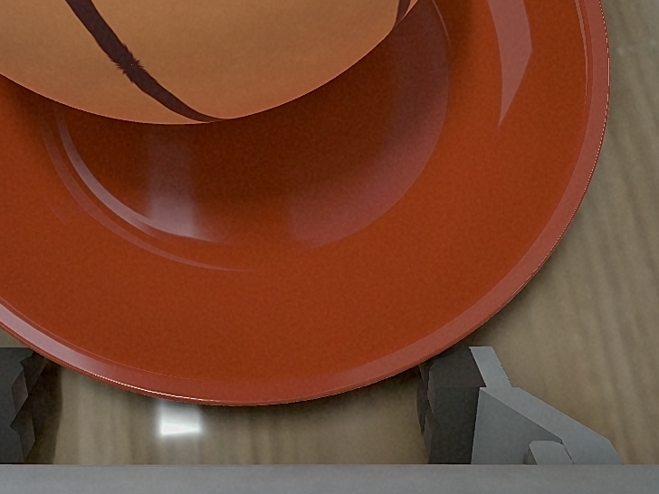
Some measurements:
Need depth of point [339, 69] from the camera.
0.13 m
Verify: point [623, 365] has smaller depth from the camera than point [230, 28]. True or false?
false
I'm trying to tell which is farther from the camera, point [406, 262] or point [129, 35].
point [406, 262]
